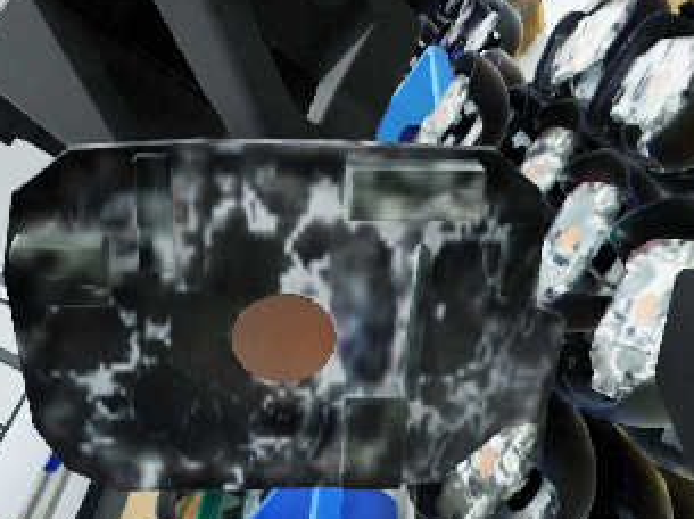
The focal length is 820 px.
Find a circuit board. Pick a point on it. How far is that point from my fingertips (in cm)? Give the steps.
Where the fingertips would meet: at (299, 322), depth ≈ 8.8 cm
Circuit board: at (424, 292), depth ≈ 8.4 cm
Forward = object depth - fingertip depth = 8.4 - 8.8 = -0.4 cm
Right of the fingertips ≈ 1.2 cm
Down from the fingertips ≈ -0.4 cm
Total distance = sqrt(forward^2 + right^2 + down^2) = sqrt((-0.4)^2 + 1.2^2 + (-0.4)^2) = 1.3 cm
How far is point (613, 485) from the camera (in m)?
0.316
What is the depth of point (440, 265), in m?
0.084
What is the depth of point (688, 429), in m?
0.083
